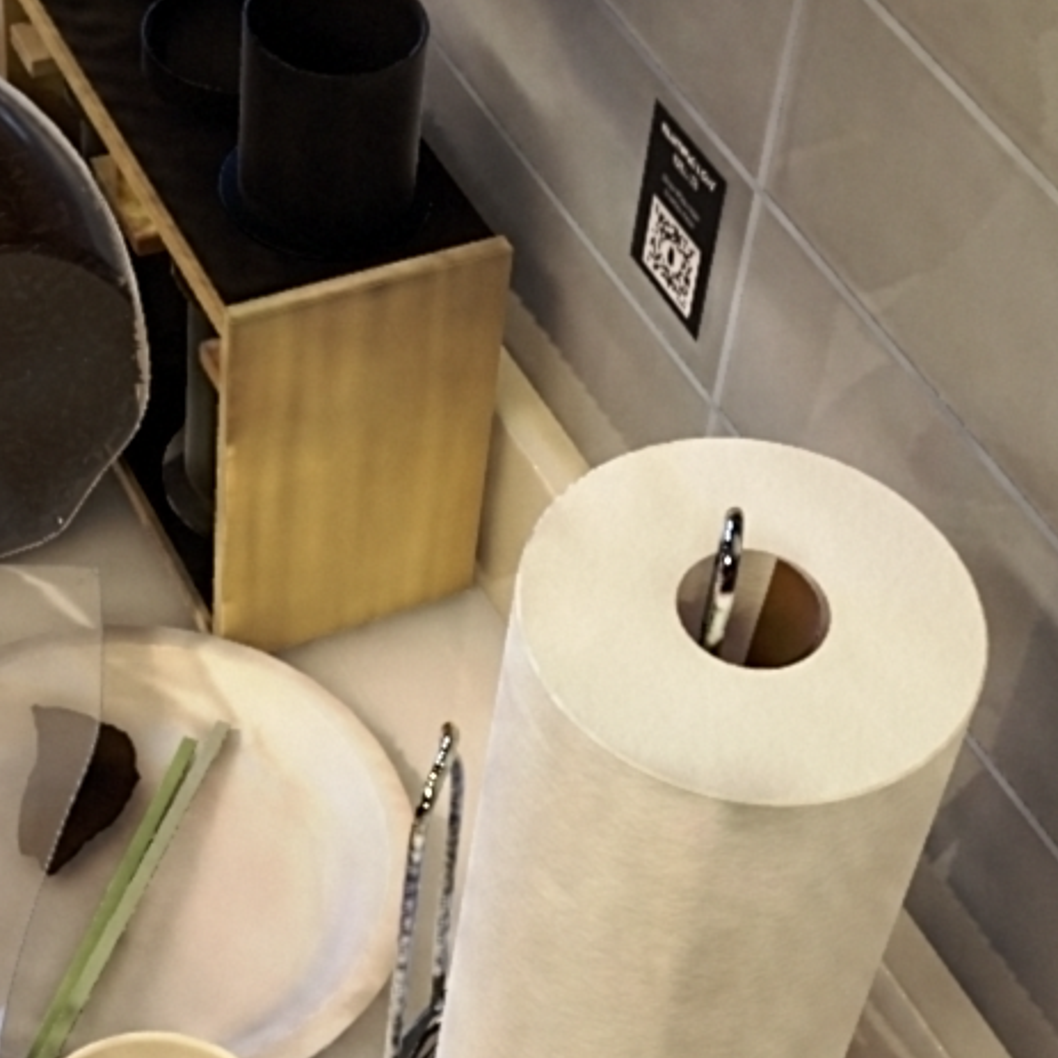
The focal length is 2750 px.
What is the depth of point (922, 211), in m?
0.84
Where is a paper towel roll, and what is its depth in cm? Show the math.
Location: (627, 812)
Edges: (473, 833), (900, 907)
Apparent size = √((900 − 473)² + (907 − 833)²) = 433 px
Real size ≈ 12.8 cm
Distance = focal length × real size / apparent size = 2750 × 12.8 / 433 = 81.3 cm
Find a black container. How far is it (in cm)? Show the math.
Location: (343, 49)
Edges: (240, 113), (422, 113)
Apparent size = 422 − 240 = 182 px
Real size ≈ 6.8 cm
Distance = focal length × real size / apparent size = 2750 × 6.8 / 182 = 102.7 cm
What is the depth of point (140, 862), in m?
1.08
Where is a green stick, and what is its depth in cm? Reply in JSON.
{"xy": [156, 846], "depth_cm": 106.7}
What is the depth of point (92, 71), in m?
1.11
